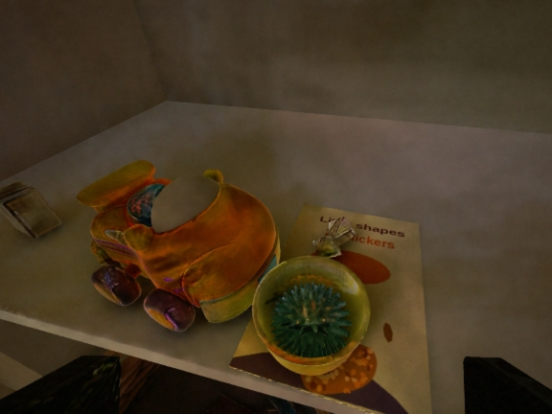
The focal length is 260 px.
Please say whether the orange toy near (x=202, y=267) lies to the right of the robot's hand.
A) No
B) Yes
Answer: A
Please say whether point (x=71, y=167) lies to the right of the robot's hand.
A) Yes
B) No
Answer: B
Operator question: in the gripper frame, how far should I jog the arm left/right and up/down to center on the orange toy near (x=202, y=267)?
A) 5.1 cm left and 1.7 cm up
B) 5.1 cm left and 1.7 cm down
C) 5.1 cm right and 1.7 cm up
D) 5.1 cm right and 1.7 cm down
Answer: A
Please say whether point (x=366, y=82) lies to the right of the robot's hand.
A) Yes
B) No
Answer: A
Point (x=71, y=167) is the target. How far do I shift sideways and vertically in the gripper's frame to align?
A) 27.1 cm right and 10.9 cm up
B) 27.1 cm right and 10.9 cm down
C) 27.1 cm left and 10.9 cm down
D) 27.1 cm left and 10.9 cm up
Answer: D
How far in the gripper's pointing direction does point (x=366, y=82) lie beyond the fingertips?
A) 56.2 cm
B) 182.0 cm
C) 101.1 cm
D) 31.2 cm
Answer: D
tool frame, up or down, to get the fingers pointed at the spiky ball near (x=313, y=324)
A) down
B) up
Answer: A
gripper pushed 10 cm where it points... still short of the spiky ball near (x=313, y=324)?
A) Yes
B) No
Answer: B
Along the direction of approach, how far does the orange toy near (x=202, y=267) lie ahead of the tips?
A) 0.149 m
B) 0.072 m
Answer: B
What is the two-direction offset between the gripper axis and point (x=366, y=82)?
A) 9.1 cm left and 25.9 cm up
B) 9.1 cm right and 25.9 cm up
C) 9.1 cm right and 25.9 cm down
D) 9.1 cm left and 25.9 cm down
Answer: B
